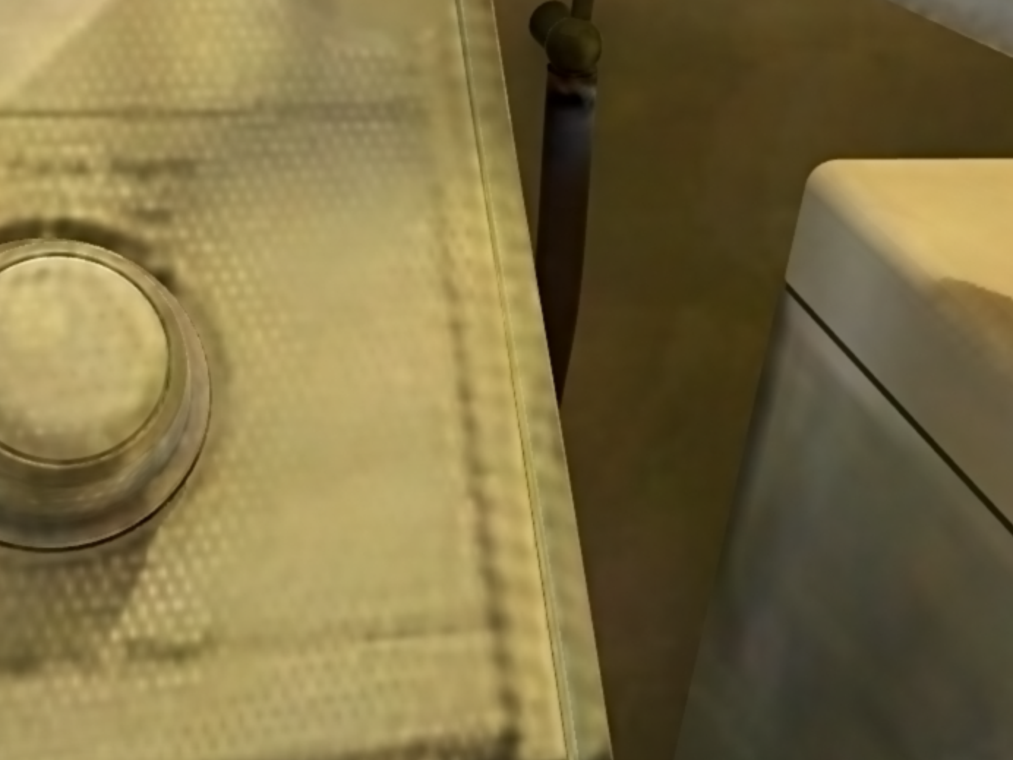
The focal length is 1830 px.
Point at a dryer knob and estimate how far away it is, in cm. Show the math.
Position in the image: (97, 404)
Opposite edges: (47, 238), (47, 547)
Apparent size = 547 - 238 = 309 px
Real size ~ 4.6 cm
Distance from the camera = focal length * real size / apparent size = 1830 * 4.6 / 309 = 27.2 cm
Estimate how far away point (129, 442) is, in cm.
26.9
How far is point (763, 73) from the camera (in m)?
0.752
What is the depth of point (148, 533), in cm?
28.4
